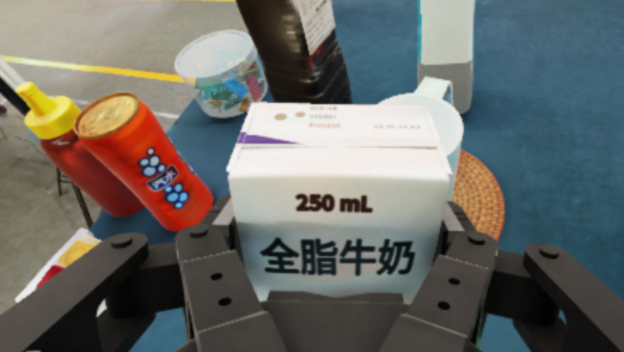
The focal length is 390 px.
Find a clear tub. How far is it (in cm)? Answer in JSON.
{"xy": [248, 90], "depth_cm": 49.5}
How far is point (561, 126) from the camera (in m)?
0.421
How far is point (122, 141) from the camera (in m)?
0.306
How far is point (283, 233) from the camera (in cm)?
12.2
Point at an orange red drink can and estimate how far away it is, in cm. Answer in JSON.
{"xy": [111, 126], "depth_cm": 30.5}
